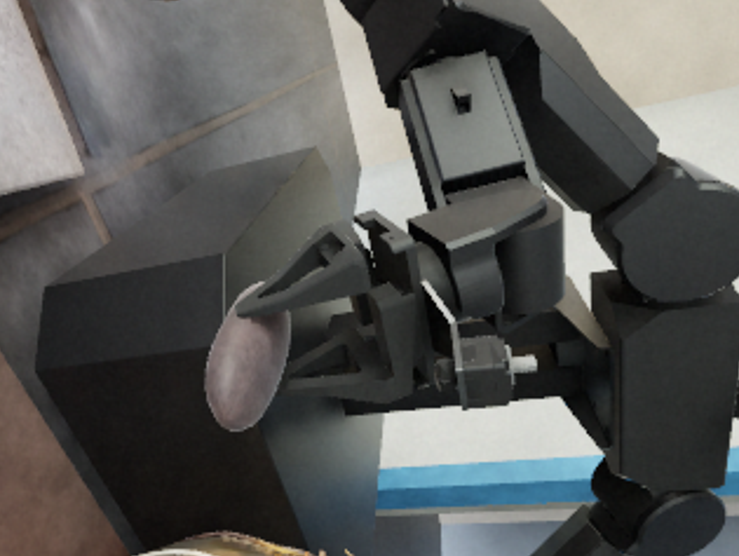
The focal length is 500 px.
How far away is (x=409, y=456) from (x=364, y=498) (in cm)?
50.8

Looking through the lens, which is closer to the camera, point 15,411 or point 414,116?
point 414,116

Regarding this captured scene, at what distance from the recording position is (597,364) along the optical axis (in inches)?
25.94

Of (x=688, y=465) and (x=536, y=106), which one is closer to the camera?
(x=536, y=106)

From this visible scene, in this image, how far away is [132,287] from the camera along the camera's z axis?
47.3 centimetres

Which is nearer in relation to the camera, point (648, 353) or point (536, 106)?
point (536, 106)

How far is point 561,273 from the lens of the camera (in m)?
0.33

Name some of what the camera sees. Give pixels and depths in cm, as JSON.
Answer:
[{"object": "dark oval stone", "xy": [261, 362], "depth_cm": 27.0}]

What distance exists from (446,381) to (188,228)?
0.43 metres

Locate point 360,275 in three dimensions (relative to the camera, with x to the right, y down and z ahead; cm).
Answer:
(-0.6, -0.1, 26.5)

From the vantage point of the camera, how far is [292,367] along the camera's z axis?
1.057ft

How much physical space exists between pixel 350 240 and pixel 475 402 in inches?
4.34

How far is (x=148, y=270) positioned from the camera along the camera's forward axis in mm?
475

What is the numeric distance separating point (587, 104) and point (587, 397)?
17.12 inches

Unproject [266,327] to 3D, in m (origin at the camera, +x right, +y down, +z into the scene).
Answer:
(-0.061, 0.029, 0.286)

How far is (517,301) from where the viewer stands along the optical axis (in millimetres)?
324

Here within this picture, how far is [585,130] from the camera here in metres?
0.47

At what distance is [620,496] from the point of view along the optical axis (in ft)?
2.26
